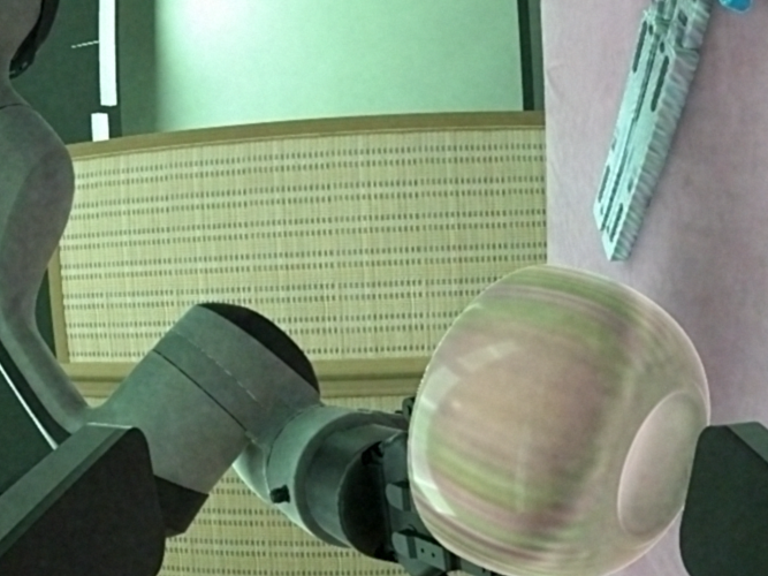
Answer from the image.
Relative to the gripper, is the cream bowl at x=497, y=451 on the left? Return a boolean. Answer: false
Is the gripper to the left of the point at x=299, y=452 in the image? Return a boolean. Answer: false
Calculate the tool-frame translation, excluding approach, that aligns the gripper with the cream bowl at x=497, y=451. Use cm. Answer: right 2 centimetres; down 4 centimetres
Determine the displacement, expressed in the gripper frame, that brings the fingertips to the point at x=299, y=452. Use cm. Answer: left 7 centimetres; down 12 centimetres; forward 25 centimetres
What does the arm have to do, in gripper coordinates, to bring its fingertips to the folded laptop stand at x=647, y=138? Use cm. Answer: right 17 centimetres; up 7 centimetres; forward 36 centimetres
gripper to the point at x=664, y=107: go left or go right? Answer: right
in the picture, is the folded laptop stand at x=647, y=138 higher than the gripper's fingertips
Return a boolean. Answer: true
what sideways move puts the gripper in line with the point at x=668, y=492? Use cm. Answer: right 8 centimetres
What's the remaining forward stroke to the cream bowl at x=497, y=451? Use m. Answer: 0.09 metres
